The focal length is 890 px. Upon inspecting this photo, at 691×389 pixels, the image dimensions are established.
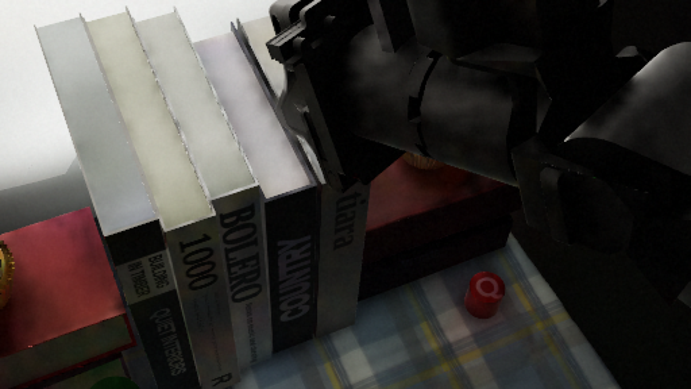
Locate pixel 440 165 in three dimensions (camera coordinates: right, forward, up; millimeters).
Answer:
(75, 706, 23)

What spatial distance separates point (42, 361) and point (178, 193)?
0.20 metres

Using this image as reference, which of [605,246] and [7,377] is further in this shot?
[7,377]

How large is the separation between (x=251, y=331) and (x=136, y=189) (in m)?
0.19

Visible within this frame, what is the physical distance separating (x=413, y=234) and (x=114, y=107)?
0.27 meters

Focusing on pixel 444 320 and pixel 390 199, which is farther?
pixel 444 320

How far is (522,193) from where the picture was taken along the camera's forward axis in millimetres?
338

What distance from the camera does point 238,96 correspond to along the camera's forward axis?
597mm

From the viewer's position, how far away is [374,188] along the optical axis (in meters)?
0.70

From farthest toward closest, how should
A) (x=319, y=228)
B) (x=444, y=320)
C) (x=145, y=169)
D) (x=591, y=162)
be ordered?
1. (x=444, y=320)
2. (x=319, y=228)
3. (x=145, y=169)
4. (x=591, y=162)

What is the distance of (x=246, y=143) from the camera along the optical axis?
0.57 meters

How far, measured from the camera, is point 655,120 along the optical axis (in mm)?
304

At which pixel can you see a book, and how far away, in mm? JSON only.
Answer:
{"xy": [249, 320], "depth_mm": 650}

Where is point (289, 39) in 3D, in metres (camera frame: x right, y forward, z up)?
(-0.025, 0.402, 0.070)

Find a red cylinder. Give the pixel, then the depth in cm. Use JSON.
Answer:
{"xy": [483, 301], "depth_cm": 72.2}

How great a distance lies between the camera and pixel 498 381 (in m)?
0.71

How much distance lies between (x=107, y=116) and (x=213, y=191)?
88 mm

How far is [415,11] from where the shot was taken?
343mm

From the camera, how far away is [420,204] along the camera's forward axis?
69.0 cm
